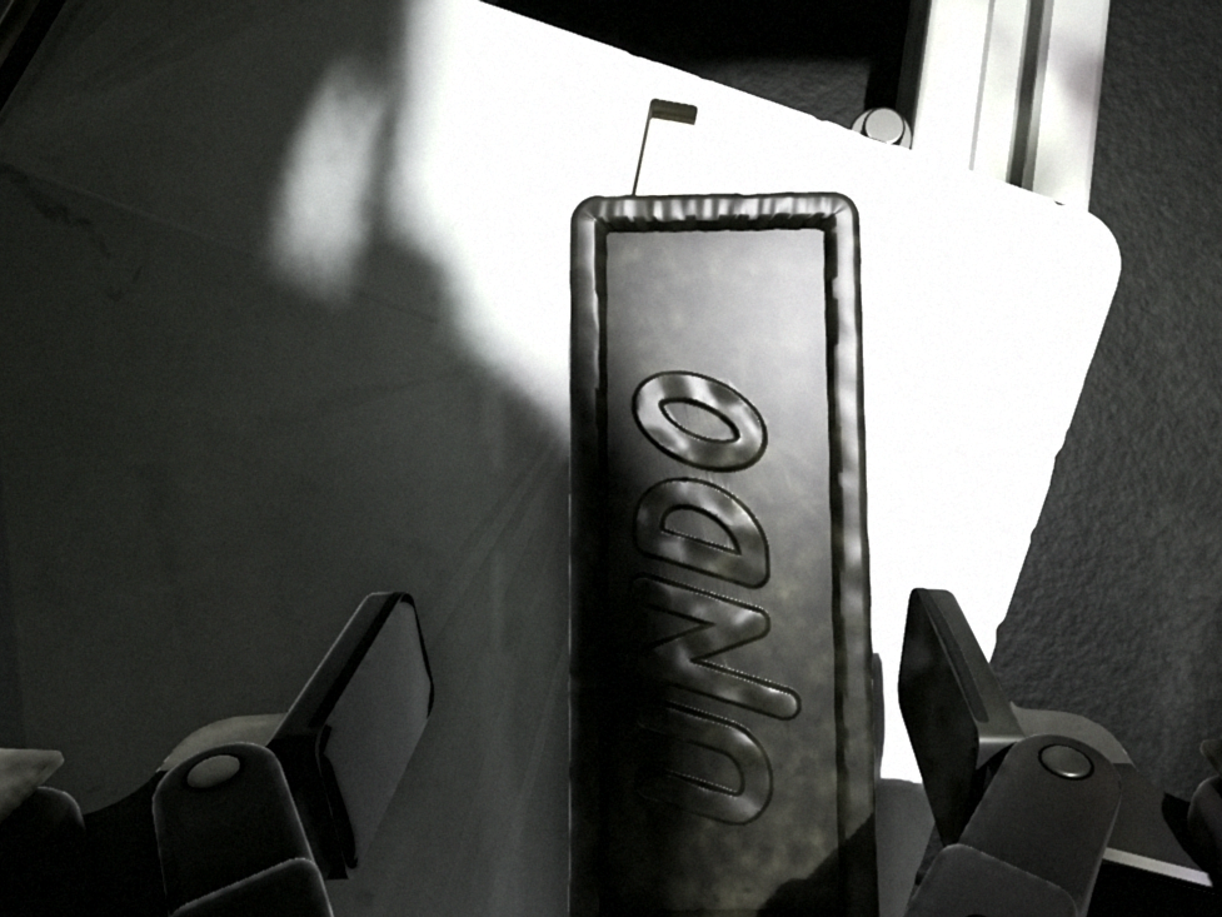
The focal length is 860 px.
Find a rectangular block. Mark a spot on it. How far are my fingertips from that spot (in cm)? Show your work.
Where the fingertips would meet: pixel (669, 607), depth ≈ 14.6 cm
Rectangular block: pixel (737, 588), depth ≈ 14.2 cm
Ahead = object depth - fingertip depth = 14.2 - 14.6 = -0.4 cm
Right of the fingertips ≈ 1.1 cm
Down from the fingertips ≈ -0.4 cm
Distance = √(ahead² + right² + down²) = √((-0.4)² + 1.1² + (-0.4)²) = 1.2 cm
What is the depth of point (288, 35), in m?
0.178
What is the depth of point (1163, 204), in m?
0.255
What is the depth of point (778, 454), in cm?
14.3
